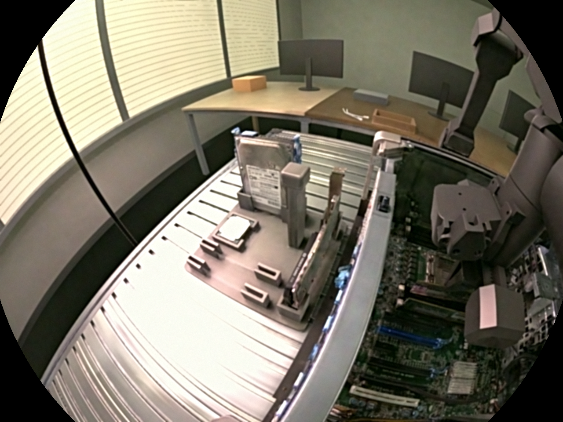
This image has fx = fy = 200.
How far are the silver processor at (236, 225) and the expansion card at (322, 238) from each other?
Answer:
~17 centimeters
Estimate the distance between the camera and the spot at (422, 196).
Answer:
~28 centimeters
i need the depth for the silver processor at (236, 225)
Answer:
~35 centimeters
Would you say the expansion card at (322, 238) or the spot at (241, 192) is farther from the camera?
Answer:
The spot at (241, 192)
Estimate how far the spot at (253, 260) lies from the spot at (310, 369) in the physical scene.
Answer:
~23 centimeters
Need to know the nearer one: the spot at (310, 369) or the spot at (162, 257).
Answer:
The spot at (310, 369)
How far into the scene is the spot at (208, 213), counting from the camera?
Answer:
~40 centimeters
